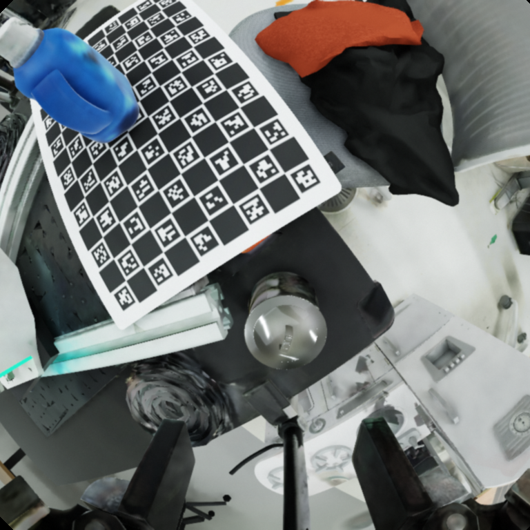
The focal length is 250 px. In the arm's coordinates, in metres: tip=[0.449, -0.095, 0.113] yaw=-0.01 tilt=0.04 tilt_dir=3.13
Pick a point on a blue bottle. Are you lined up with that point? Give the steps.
Blue bottle: pixel (66, 70)
Spot straight below the gripper: (278, 332)
Offset right in the picture: about -0.113 m
Offset up in the picture: about 0.161 m
Picture right, in the arm's axes = (cos(yaw), sin(yaw)) = (cos(-0.01), sin(-0.01)) = (1.000, -0.010)
Picture up, in the arm's axes = (-sin(yaw), cos(yaw)) = (0.010, 1.000)
Move = offset right * picture right + offset up * picture up = -0.113 * (1.000, -0.010) + 0.161 * (0.010, 1.000) = (-0.111, 0.162) m
Goal = tip + move = (0.449, -0.095) + (-0.111, 0.162) = (0.338, 0.067) m
Length of the move = sqrt((-0.111)^2 + 0.162^2) = 0.196 m
Lined up (within 0.02 m)? 0.196 >= 0.02, so no
